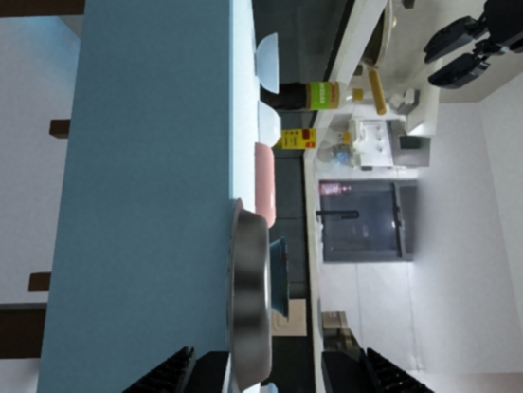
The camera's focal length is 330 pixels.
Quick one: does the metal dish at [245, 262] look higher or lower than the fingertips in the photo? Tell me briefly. In the photo, the metal dish at [245, 262] appears higher than the fingertips.
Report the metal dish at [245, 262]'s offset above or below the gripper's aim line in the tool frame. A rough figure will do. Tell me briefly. Estimate: 1in up.
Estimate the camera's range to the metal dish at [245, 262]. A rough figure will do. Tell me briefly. 7in or so.
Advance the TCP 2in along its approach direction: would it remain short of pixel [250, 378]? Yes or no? no
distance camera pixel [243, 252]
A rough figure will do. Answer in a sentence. Its depth is about 7in.
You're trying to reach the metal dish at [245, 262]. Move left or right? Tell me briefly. Left, judging by the image.
